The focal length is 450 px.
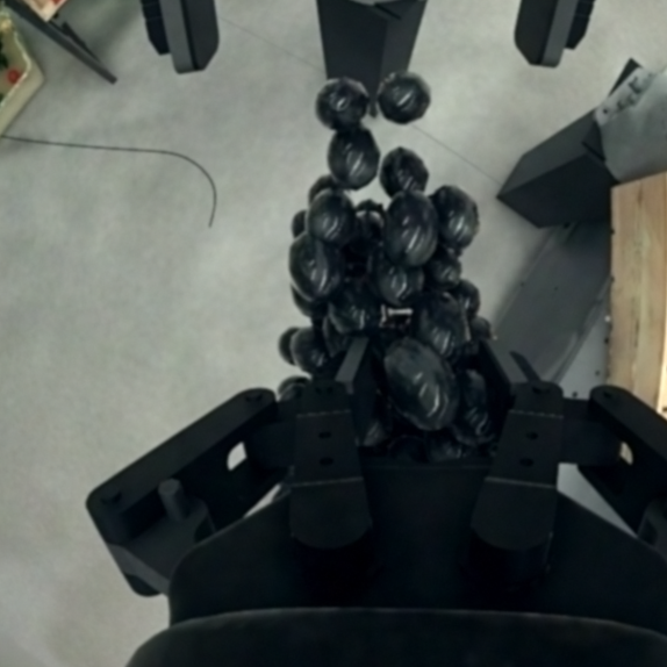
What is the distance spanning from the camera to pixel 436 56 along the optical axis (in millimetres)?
966

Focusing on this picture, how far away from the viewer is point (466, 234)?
0.143 meters

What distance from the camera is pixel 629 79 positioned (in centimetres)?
50.8

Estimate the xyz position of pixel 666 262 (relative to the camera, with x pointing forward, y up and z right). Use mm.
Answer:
(430, 86, 403)

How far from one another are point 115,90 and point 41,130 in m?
0.279

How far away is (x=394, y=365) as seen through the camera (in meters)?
0.122

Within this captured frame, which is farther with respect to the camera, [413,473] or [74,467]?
[74,467]

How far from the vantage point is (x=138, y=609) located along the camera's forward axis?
1.260 metres

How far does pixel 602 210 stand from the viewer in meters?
0.677

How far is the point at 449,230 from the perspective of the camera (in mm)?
144

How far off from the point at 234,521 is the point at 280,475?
21 mm

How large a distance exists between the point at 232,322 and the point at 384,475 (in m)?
1.045

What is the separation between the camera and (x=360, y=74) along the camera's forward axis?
0.792 metres

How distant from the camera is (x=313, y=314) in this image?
16.5cm

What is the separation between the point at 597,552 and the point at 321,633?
52 millimetres

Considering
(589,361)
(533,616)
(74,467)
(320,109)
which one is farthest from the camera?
(74,467)

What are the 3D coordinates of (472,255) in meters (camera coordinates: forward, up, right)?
(1.035, 0.192, 0.336)

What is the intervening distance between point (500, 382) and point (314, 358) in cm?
8.2

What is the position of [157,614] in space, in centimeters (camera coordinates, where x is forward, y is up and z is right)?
(125.7, -94.6, -65.5)

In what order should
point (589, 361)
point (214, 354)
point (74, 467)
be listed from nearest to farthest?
point (589, 361) → point (214, 354) → point (74, 467)

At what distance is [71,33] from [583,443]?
1511 millimetres

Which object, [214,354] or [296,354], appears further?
[214,354]

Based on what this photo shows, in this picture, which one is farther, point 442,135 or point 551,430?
point 442,135
